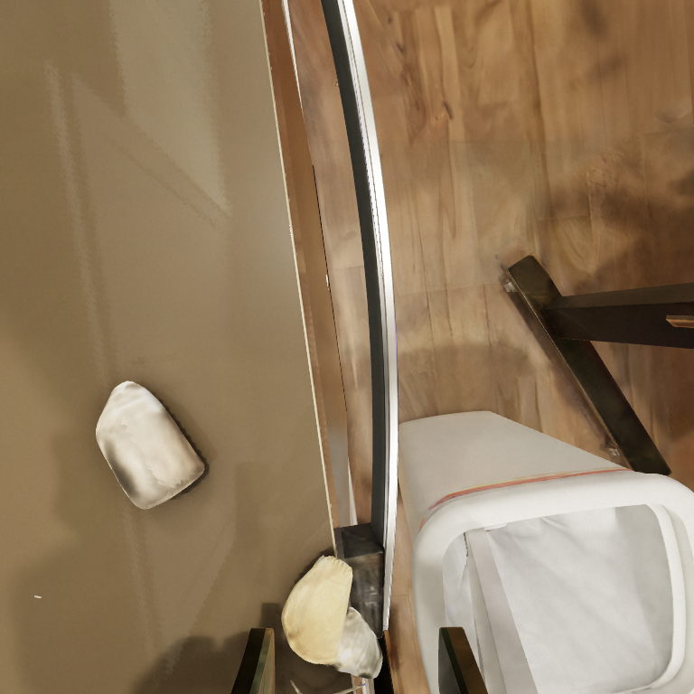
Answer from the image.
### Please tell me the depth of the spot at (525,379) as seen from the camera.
41.9 inches

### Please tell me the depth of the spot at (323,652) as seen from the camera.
4.8 inches

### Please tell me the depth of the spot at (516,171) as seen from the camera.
40.7 inches

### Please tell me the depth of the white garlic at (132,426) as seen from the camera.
4.7 inches

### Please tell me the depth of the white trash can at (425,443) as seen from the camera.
32.4 inches

